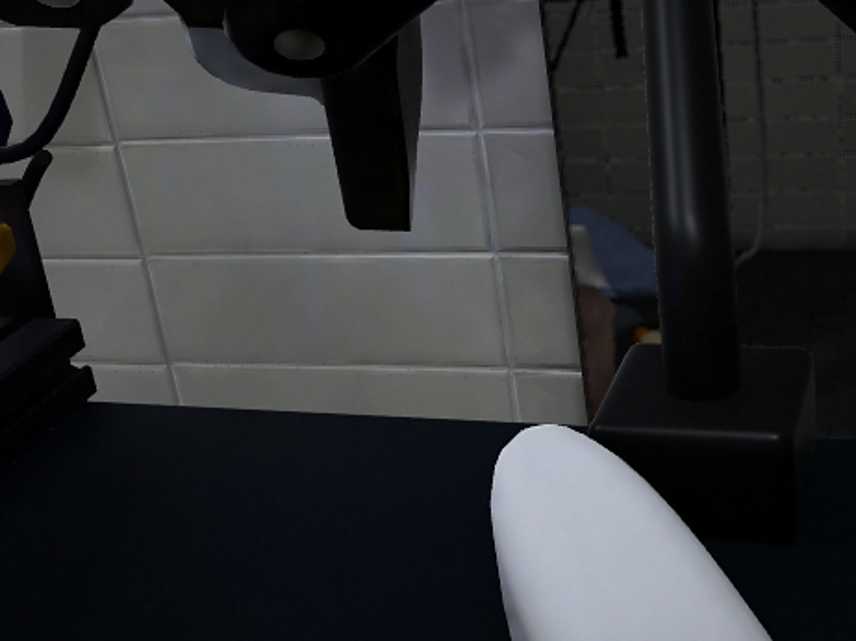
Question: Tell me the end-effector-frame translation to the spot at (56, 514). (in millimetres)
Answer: 146 millimetres to the left, then 13 millimetres up, then 234 millimetres forward

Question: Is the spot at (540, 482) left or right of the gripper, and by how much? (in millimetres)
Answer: 16 millimetres to the left

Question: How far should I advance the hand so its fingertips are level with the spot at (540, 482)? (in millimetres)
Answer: 144 millimetres

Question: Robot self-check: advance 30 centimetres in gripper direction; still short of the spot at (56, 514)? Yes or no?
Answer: no

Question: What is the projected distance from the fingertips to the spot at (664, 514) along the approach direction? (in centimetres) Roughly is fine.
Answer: 13 centimetres

